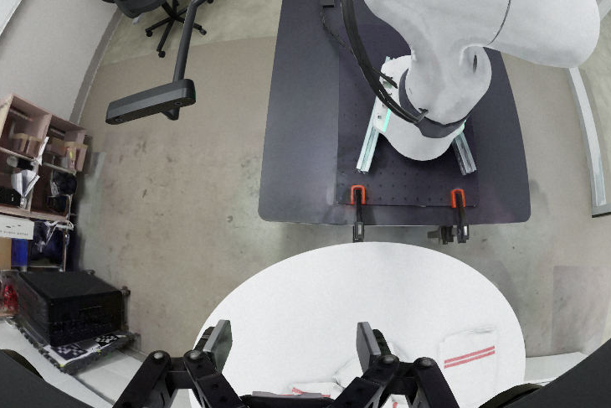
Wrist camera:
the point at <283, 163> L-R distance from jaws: Left by 3 cm.
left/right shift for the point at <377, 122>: Right by 15 cm.
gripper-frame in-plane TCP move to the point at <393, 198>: Right by 19 cm; up by 4 cm.
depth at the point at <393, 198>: 52 cm.
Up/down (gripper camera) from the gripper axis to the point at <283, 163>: Up.
